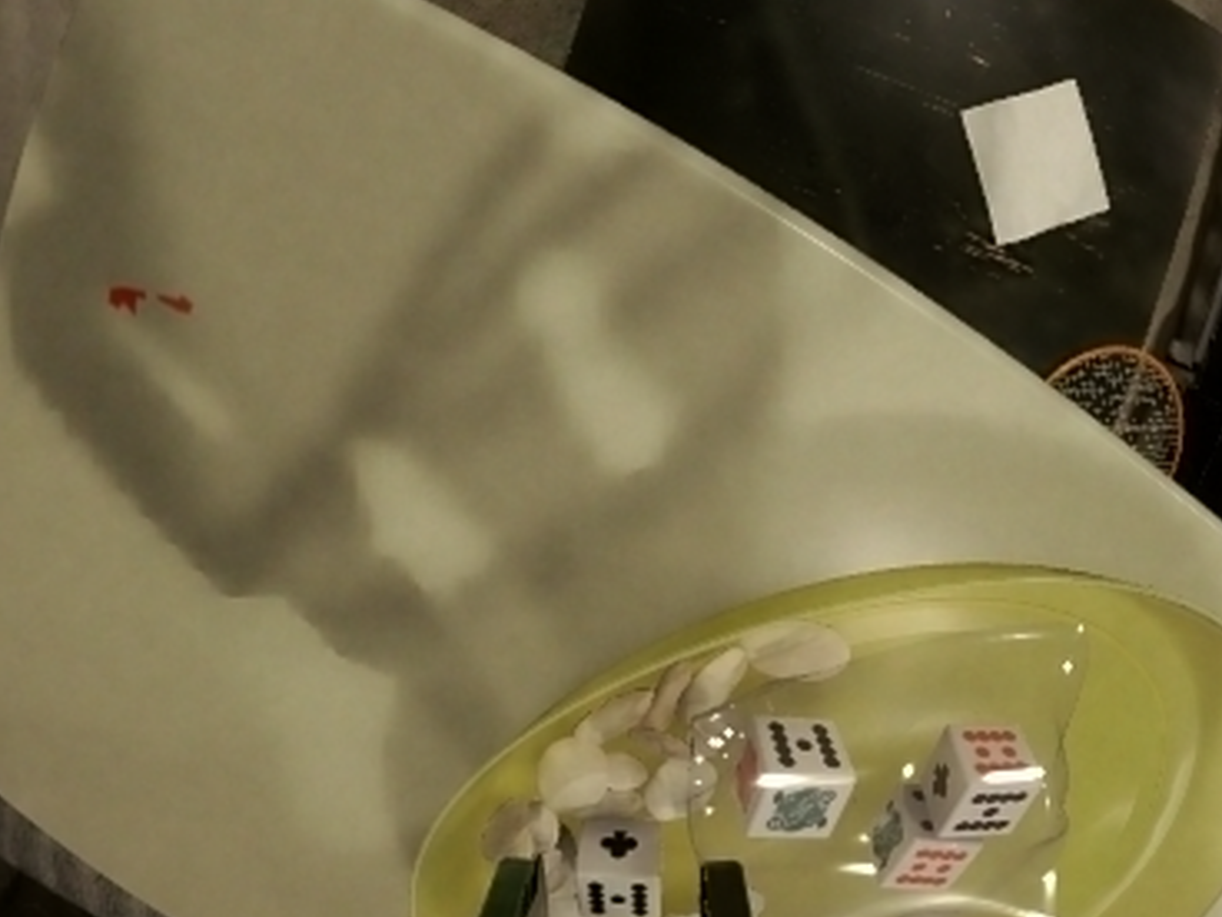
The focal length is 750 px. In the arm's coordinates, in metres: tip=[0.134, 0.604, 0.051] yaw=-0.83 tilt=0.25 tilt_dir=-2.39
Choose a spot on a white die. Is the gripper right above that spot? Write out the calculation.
White die: at (619, 888)
Spot straight below the gripper: (628, 815)
Gap right in the picture ≈ -0.001 m
Gap up in the picture ≈ -0.004 m
Picture right, in the arm's axes = (cos(yaw), sin(yaw)) = (cos(-0.83), sin(-0.83)) = (0.675, -0.738)
Picture up, in the arm's axes = (-sin(yaw), cos(yaw)) = (0.738, 0.675)
Move = gap right × picture right + gap up × picture up = -0.001 × (0.675, -0.738) + (-0.004) × (0.738, 0.675) = (-0.004, -0.002) m
Target = tip + move = (0.134, 0.604) + (-0.004, -0.002) = (0.130, 0.602) m
Distance to move = √((-0.004)² + (-0.002)²) = 0.004 m
Lined up (within 0.02 m)? 0.004 < 0.02, so yes
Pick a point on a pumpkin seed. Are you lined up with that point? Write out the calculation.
Pumpkin seed: at (569, 765)
Spot straight below the gripper: (628, 815)
Gap right in the picture ≈ -0.010 m
Gap up in the picture ≈ 0.017 m
Picture right, in the arm's axes = (cos(yaw), sin(yaw)) = (cos(-0.83), sin(-0.83)) = (0.675, -0.738)
Picture up, in the arm's axes = (-sin(yaw), cos(yaw)) = (0.738, 0.675)
Move = gap right × picture right + gap up × picture up = -0.010 × (0.675, -0.738) + 0.017 × (0.738, 0.675) = (0.006, 0.019) m
Target = tip + move = (0.134, 0.604) + (0.006, 0.019) = (0.140, 0.623) m
Distance to move = √(0.006² + 0.019²) = 0.01992 m
Lined up (within 0.02 m)? 0.01992 < 0.02, so yes
